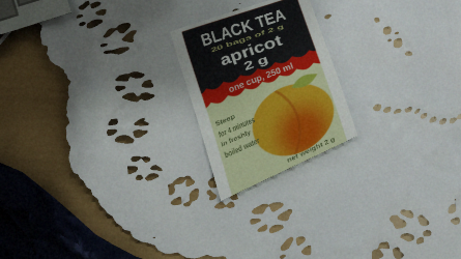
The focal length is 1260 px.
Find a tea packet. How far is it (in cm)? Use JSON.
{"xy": [294, 98], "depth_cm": 47.6}
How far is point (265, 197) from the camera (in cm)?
46.7
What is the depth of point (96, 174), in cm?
46.4
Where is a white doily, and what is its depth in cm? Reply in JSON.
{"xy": [356, 194], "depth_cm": 46.9}
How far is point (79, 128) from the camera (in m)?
0.47
